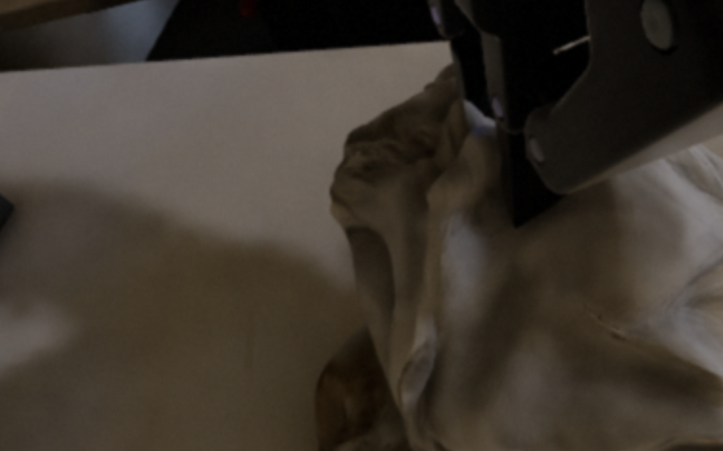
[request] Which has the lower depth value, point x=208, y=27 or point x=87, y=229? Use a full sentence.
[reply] Point x=208, y=27 and point x=87, y=229 differ in depth, and the closer of them is point x=87, y=229.
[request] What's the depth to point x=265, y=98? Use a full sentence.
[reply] The camera depth at point x=265, y=98 is 0.380 meters.
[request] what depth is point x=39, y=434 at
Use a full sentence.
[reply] Point x=39, y=434 sits 0.280 meters from the camera.
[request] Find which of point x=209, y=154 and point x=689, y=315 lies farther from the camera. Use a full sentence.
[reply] Out of point x=209, y=154 and point x=689, y=315, the one further from the camera is point x=209, y=154.
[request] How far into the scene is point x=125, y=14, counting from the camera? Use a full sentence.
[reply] From where the picture was taken, point x=125, y=14 is about 1.764 meters away.
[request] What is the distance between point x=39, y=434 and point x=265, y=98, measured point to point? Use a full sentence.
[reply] The 3D distance between point x=39, y=434 and point x=265, y=98 comes to 0.239 meters.
